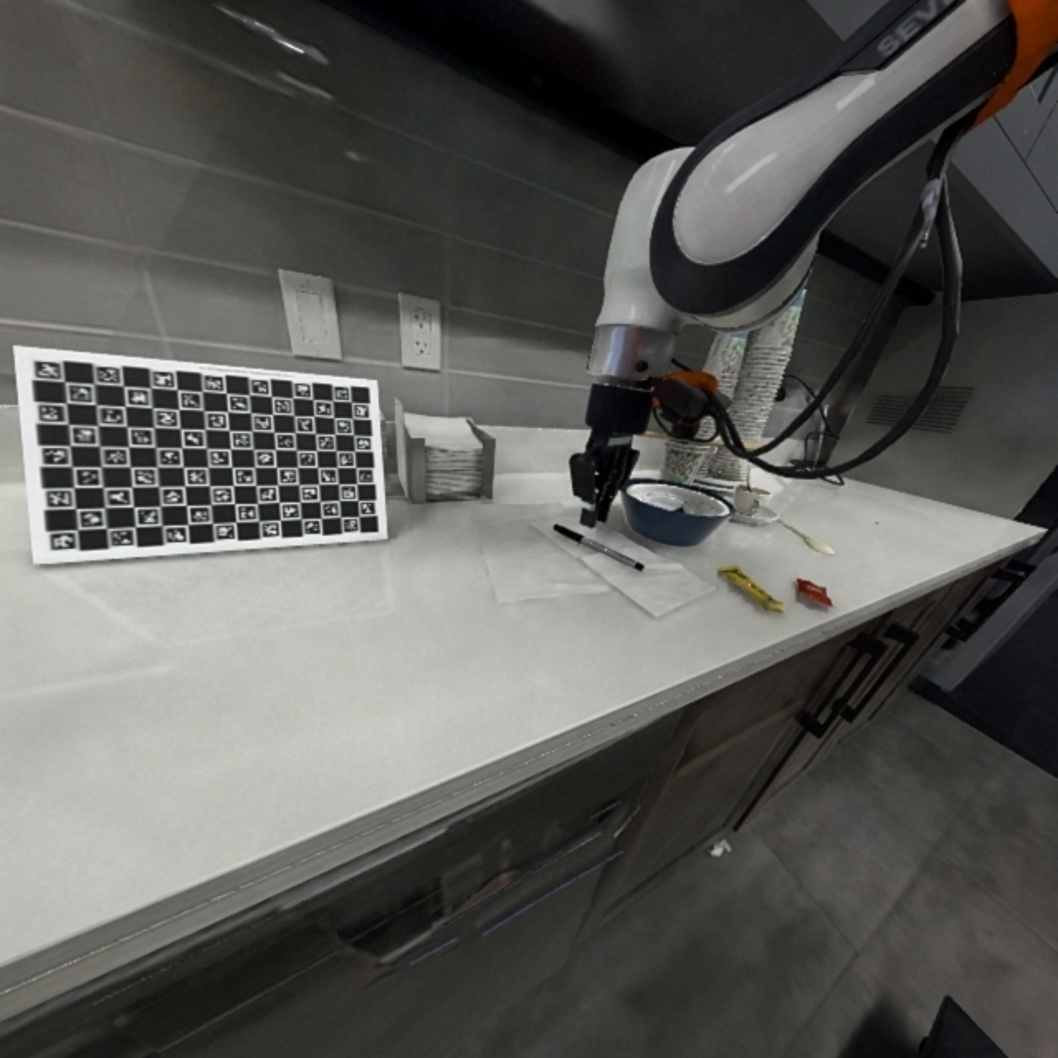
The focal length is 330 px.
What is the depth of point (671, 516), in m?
0.463
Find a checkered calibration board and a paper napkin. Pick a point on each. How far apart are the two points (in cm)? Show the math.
Checkered calibration board: pixel (199, 445), depth: about 35.7 cm
Paper napkin: pixel (667, 579), depth: about 41.1 cm
Offset across the image: about 54.9 cm
Depth offset = 41.1 - 35.7 = 5.4 cm
Straight-line distance = sqrt(offset across the image^2 + depth offset^2) = sqrt(54.9^2 + 5.4^2) = 55.2 cm
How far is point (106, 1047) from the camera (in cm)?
16.6
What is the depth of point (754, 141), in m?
0.184
